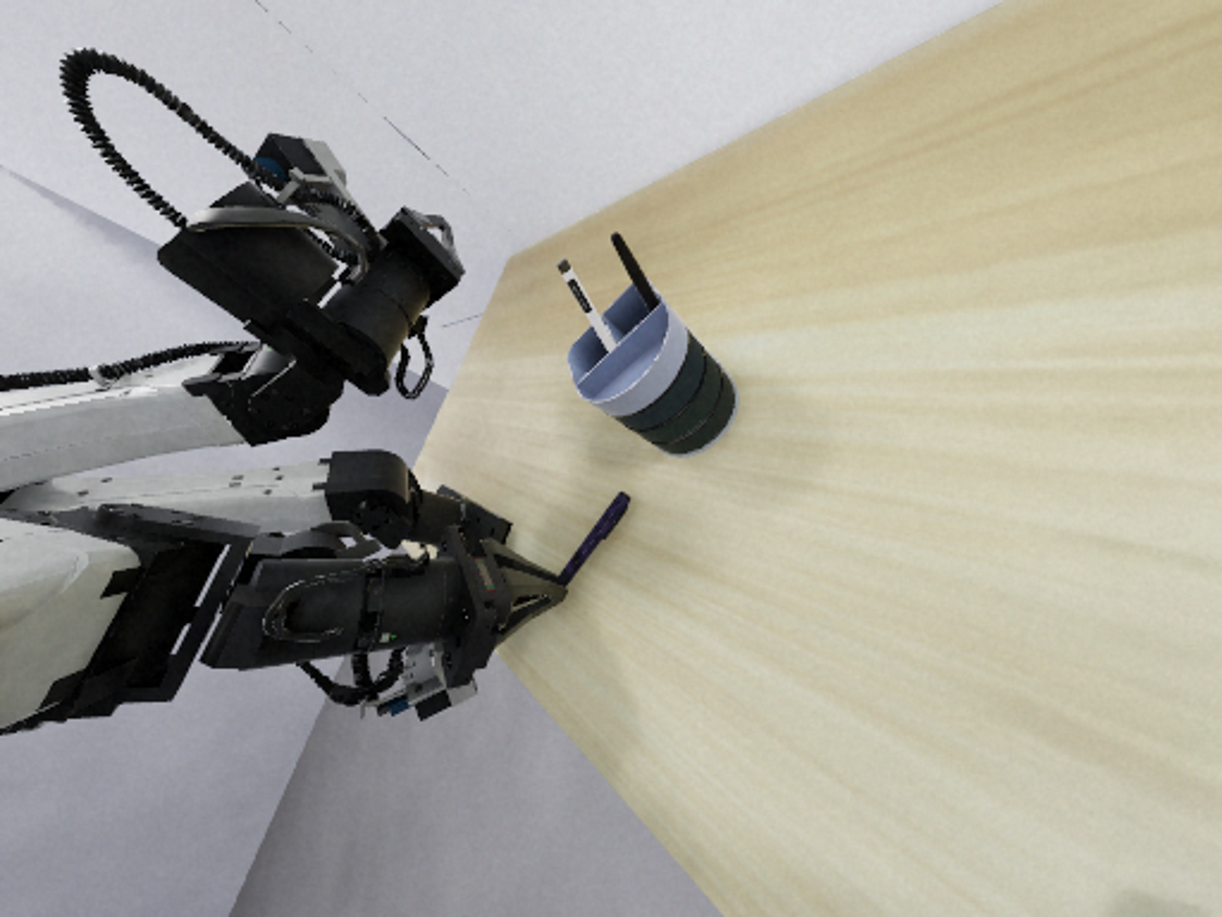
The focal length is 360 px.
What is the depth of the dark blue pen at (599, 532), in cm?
31.9
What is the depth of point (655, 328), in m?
0.236
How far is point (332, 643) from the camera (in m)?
0.203
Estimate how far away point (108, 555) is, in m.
0.138
